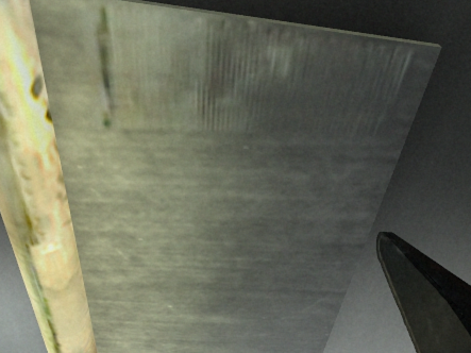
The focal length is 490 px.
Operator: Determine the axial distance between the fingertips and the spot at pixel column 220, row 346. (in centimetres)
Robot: 0.7 cm along the approach axis.
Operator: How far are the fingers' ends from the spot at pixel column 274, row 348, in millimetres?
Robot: 64 mm away.
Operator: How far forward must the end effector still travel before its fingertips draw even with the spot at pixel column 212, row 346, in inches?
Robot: It's 0.3 in.
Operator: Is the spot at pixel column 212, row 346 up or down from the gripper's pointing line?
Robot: Move down.
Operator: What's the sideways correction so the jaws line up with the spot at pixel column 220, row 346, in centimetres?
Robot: Around 1.1 cm right.
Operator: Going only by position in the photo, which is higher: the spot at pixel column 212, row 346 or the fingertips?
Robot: In the photo, the fingertips appear higher than the spot at pixel column 212, row 346.
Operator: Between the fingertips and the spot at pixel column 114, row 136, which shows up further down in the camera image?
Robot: In the camera image, the fingertips appear further down.
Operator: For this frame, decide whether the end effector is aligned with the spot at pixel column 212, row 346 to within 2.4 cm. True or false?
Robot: False.
